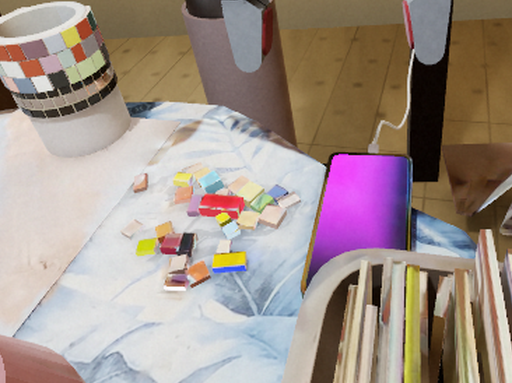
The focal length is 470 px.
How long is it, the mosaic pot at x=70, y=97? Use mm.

Probably 170 millimetres.

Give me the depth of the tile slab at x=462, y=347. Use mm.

Maybe 216 millimetres.

